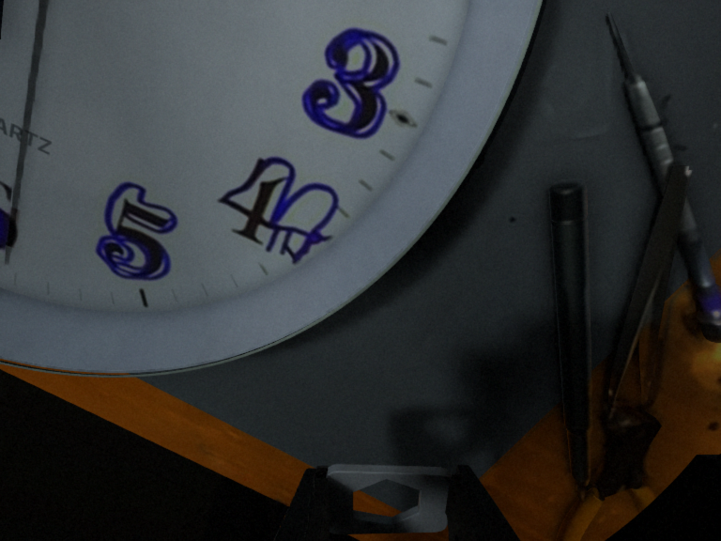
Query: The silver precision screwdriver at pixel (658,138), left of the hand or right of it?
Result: right
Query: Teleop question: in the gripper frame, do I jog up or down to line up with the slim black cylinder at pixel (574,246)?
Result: up
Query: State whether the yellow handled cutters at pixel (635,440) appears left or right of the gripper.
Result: right
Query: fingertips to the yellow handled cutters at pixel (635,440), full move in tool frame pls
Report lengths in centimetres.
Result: right by 10.4cm; down by 5.1cm; forward by 5.3cm
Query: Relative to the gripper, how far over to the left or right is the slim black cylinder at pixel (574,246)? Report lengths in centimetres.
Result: right by 6.2cm
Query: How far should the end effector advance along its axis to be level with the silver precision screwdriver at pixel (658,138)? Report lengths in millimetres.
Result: 69mm
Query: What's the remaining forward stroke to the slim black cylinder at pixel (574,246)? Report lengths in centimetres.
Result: 6.0cm
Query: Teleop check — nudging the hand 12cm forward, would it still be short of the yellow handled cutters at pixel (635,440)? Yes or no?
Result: no
